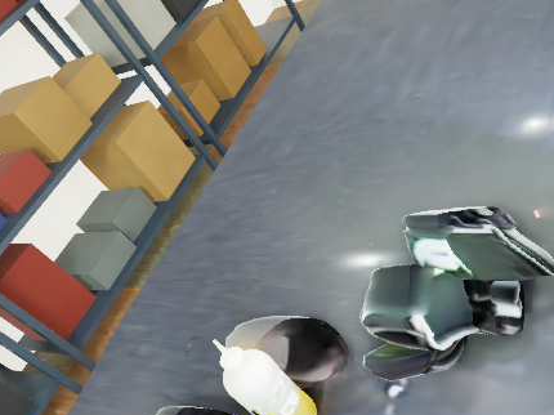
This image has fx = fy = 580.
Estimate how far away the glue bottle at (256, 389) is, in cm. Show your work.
True size ~ 6.0 cm
Endpoints: (242, 404), (279, 367)
Apparent size = sqrt((279 - 242)**2 + (404 - 367)**2) = 52 px
Depth = focal length * true size / apparent size = 580 * 6.0 / 52 = 66.9 cm
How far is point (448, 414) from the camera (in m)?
0.682
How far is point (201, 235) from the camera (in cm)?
114.6
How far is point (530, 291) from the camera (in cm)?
73.7
